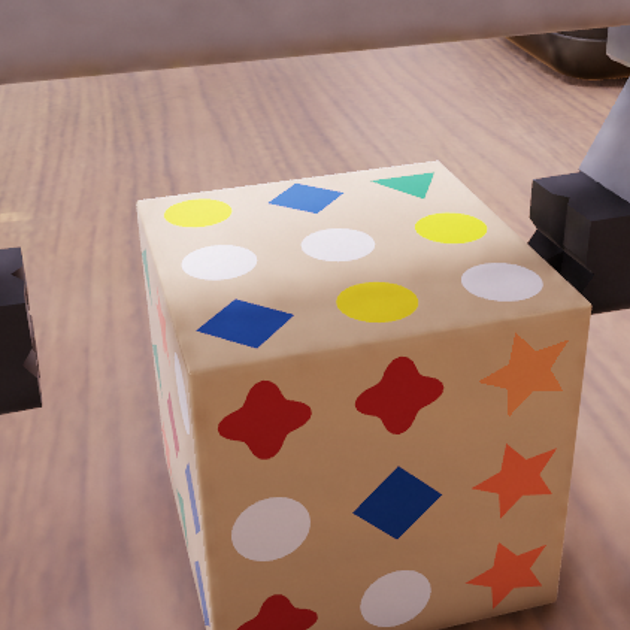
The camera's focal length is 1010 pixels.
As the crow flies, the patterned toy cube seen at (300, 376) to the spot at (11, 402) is 4 cm.
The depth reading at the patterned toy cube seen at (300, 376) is 13 cm.
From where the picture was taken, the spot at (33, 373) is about 13 cm away.
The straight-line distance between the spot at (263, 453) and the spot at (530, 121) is 26 cm.
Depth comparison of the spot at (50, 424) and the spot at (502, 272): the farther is the spot at (50, 424).
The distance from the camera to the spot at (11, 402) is 13 cm.
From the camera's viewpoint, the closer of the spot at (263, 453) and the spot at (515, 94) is the spot at (263, 453).
